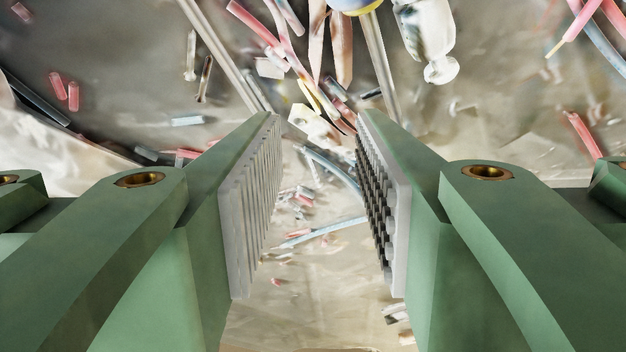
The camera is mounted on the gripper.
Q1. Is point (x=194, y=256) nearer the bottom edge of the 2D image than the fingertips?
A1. Yes.

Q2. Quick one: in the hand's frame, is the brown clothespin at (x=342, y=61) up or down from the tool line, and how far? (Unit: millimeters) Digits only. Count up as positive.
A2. 26

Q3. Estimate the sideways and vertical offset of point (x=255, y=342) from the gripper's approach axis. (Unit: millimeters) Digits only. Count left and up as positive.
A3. (75, -306)

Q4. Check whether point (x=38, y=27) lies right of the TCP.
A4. No.

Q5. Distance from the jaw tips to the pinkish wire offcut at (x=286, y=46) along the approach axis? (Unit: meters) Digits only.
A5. 0.023

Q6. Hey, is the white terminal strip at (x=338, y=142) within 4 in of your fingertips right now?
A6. Yes.

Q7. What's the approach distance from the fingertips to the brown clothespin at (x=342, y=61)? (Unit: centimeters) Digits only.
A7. 2.2

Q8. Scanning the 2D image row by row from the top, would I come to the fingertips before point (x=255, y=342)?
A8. Yes.

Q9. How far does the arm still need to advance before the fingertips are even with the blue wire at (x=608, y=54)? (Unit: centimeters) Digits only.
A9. 2.8

